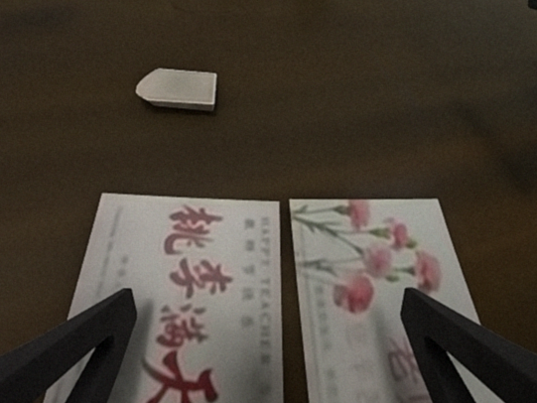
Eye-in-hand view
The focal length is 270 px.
How far is the fingertip position from the white eraser? Answer in millimetres. Digits only.
Answer: 128
To center the gripper on point column 6, row 284, go left or right?
Answer: left
